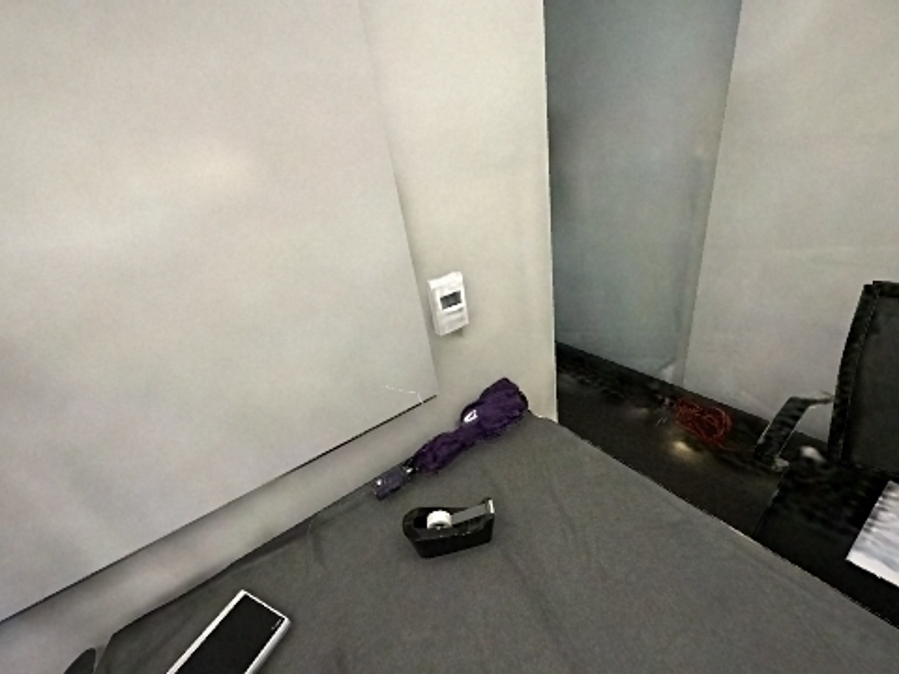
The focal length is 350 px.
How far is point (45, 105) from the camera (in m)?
0.380
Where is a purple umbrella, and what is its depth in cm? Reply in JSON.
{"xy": [493, 416], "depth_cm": 82.4}
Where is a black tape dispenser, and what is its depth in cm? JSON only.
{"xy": [461, 538], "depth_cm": 58.8}
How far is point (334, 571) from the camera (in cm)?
60.7
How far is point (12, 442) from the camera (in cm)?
43.8
